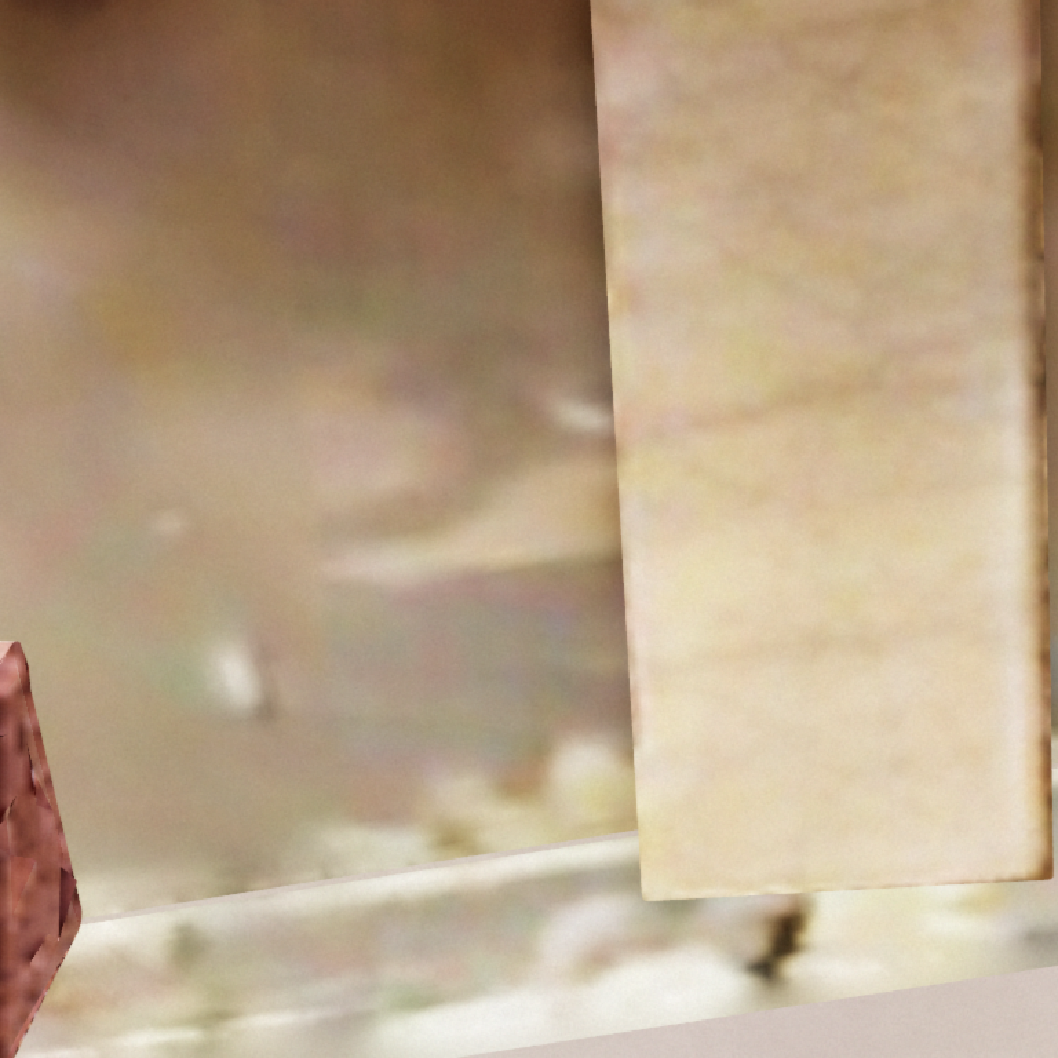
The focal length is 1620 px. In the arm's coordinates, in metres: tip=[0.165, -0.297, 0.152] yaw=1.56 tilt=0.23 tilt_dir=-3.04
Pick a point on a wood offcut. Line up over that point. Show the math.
Wood offcut: at (810, 321)
Where the gripper would land: (753, 439)
Offset right in the image ≈ 0.007 m
Offset up in the image ≈ 0.015 m
Image right, in the arm's axes = (cos(yaw), sin(yaw)) = (cos(1.56), sin(1.56)) = (0.011, 1.000)
Image up, in the arm's axes = (-sin(yaw), cos(yaw)) = (-1.000, 0.011)
Move = offset right · image right + offset up · image up = 0.007 · (0.011, 1.000) + 0.015 · (-1.000, 0.011) = (-0.015, 0.007) m
Goal = tip + move = (0.165, -0.297) + (-0.015, 0.007) = (0.150, -0.290) m
Length of the move = √((-0.015)² + 0.007²) = 0.017 m
Lined up already (within 0.02 m)? 0.017 < 0.02, so yes
